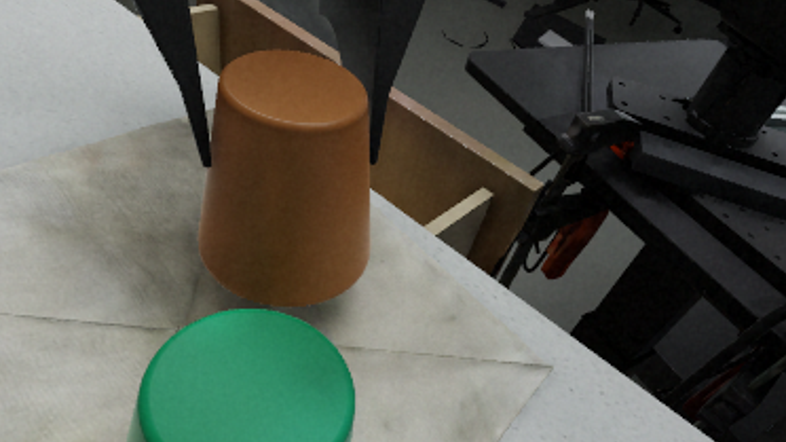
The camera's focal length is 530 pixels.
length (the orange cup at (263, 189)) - 0.099 metres.
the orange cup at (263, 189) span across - 0.063 metres.
